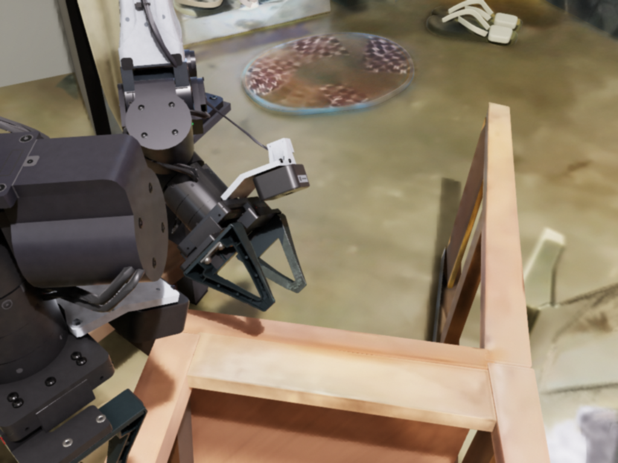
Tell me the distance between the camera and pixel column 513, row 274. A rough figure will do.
30 in.
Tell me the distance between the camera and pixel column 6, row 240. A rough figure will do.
12 in.
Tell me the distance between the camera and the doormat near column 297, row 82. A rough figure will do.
68 in.
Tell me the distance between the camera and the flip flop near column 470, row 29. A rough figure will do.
75 in.
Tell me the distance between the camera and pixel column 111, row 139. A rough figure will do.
12 in.
